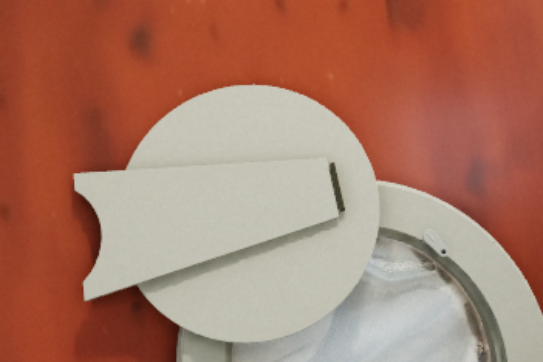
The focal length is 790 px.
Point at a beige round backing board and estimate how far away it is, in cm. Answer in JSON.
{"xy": [232, 251], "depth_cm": 50.5}
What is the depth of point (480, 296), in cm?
50.5
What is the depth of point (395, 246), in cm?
52.0
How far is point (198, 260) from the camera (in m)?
0.507
